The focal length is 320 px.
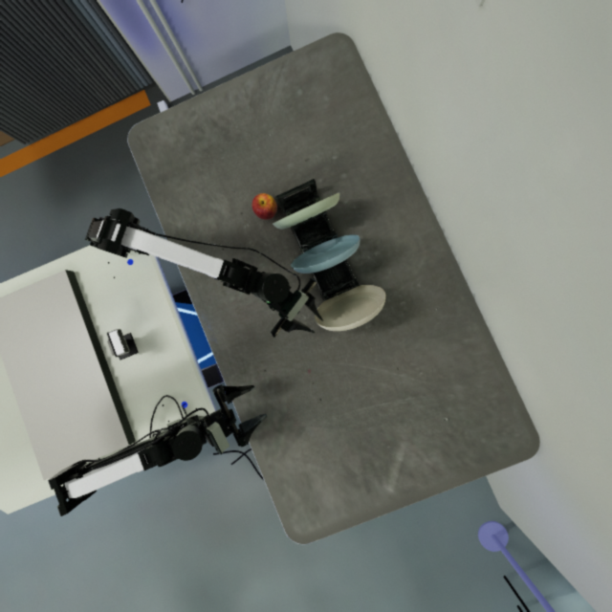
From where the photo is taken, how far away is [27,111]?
165.2 cm

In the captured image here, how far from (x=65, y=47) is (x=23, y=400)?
154.1cm

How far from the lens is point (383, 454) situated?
923 mm

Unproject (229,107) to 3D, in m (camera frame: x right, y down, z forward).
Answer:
(-0.239, -0.616, 1.001)

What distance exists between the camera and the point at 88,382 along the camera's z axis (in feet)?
3.106

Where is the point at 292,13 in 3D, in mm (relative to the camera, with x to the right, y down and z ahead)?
(-65, -1365, 1507)

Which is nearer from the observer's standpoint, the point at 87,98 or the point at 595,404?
the point at 595,404

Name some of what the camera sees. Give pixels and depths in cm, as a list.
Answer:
- red apple (262,210): 91.2 cm
- blue plate (348,243): 90.2 cm
- green plate (312,212): 78.0 cm

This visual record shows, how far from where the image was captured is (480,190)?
70.1 centimetres

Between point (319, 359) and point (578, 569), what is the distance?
107.5cm

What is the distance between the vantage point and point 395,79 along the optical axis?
852mm

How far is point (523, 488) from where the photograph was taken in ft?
3.899

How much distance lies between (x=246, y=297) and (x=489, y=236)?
25.87 inches

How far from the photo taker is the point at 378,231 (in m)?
0.953

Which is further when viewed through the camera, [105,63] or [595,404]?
[105,63]

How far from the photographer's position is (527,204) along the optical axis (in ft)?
1.922

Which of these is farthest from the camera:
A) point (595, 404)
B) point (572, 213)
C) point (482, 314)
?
point (482, 314)

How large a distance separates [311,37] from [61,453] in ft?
5.898
